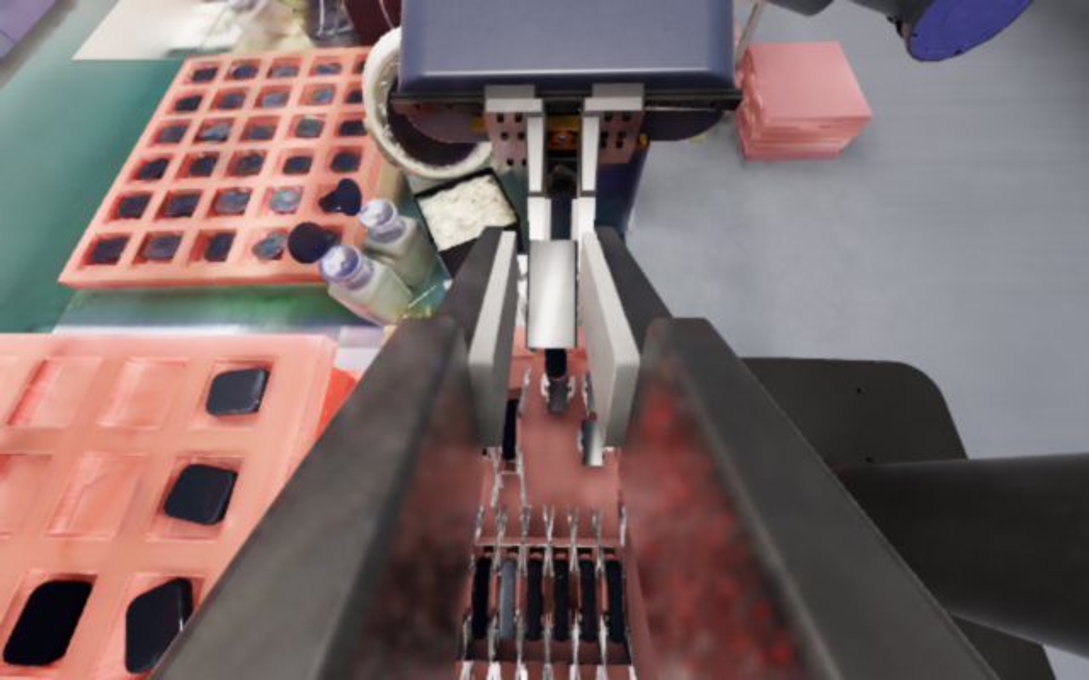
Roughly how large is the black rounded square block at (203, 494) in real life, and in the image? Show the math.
Actual span ≈ 4.1 cm
Edges: (173, 485), (229, 502)
Span in pixels = √((229 - 173)² + (502 - 485)²) = 59 px
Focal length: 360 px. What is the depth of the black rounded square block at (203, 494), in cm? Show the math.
Depth = focal length × actual span / span in pixels = 360 × 4.1 / 59 = 25.0 cm
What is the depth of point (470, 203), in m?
0.419
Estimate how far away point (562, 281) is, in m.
0.104
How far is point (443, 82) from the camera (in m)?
0.157
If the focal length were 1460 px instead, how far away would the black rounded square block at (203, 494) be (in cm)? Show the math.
Depth = focal length × actual span / span in pixels = 1460 × 4.1 / 59 = 101.5 cm
